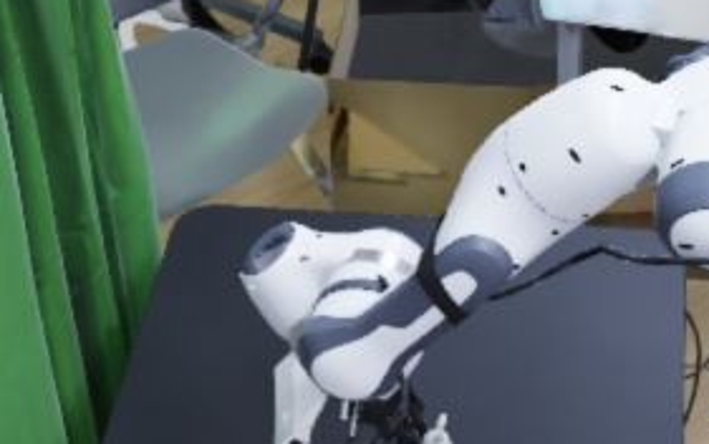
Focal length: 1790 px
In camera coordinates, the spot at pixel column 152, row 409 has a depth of two hundred eighteen centimetres.
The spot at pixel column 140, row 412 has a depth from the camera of two hundred eighteen centimetres.
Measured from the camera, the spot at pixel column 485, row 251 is one hundred fifty-five centimetres away.
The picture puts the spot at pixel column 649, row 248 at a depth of two hundred thirty-eight centimetres.
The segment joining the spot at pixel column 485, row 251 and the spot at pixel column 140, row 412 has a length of seventy-five centimetres.
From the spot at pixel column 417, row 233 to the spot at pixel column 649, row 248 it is thirty centimetres.
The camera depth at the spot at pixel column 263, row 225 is two hundred forty-four centimetres.
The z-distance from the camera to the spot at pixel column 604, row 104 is one hundred forty-eight centimetres.
